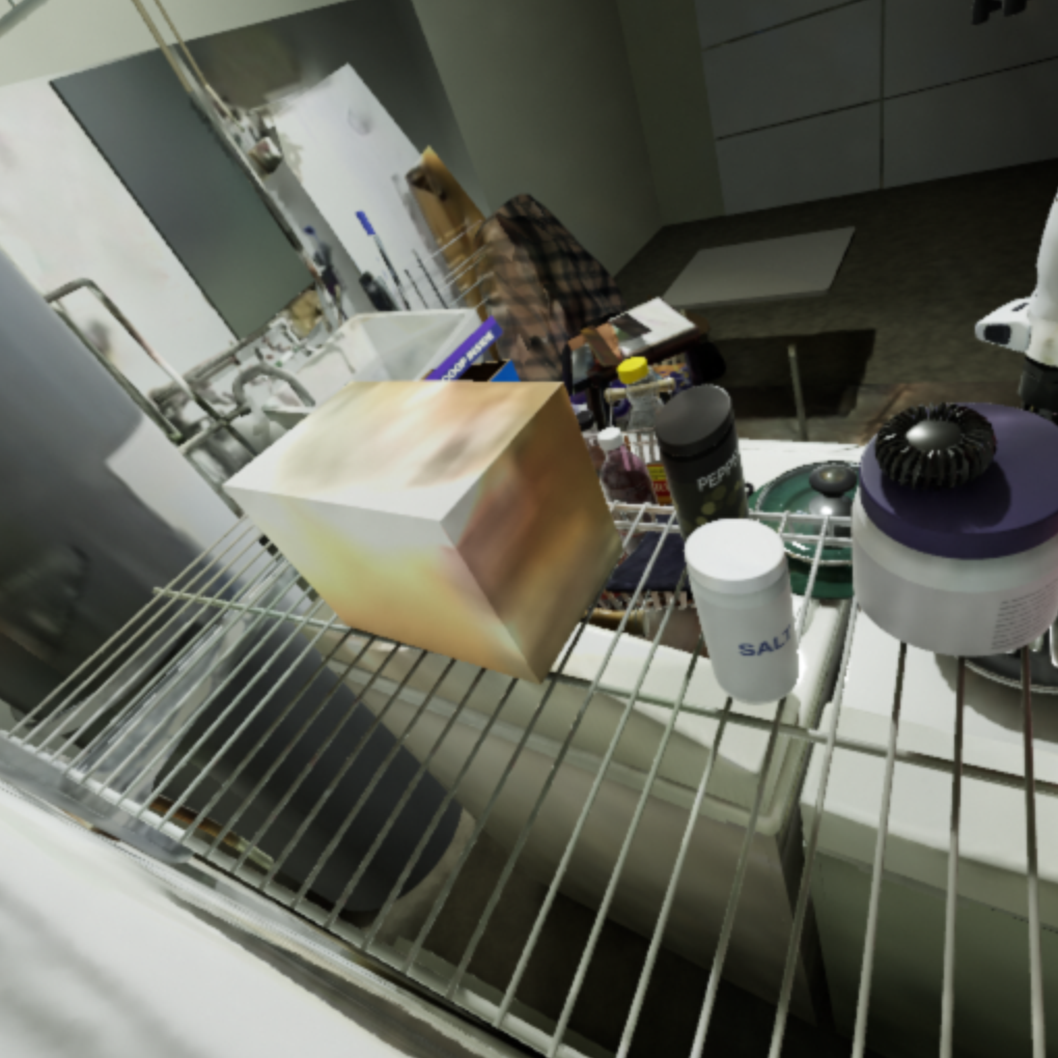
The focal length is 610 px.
Give the depth of the white salt shaker relative to the camera. Reply in plain English. The white salt shaker sits about 25.4 centimetres away.
If I'm looking through this camera, how far away is the black cylindrical container at pixel (710, 494)? Reply in plain English. Depth: 35.8 centimetres.
For the white salt shaker, is its width over 2 centimetres? (yes/no) Yes.
